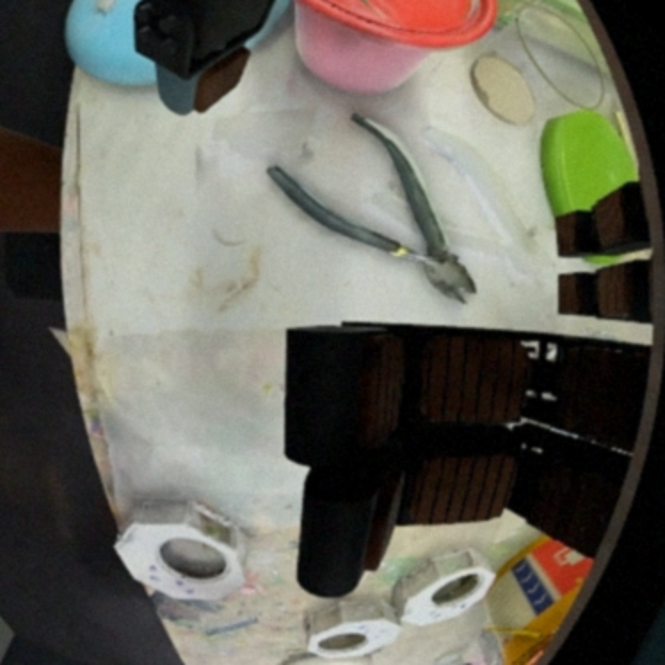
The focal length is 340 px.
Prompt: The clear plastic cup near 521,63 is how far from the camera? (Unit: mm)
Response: About 144 mm from the camera.

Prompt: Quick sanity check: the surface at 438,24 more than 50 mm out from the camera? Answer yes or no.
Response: yes

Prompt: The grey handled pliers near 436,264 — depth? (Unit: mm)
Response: Depth: 226 mm.

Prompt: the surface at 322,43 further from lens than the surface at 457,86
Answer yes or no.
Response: no

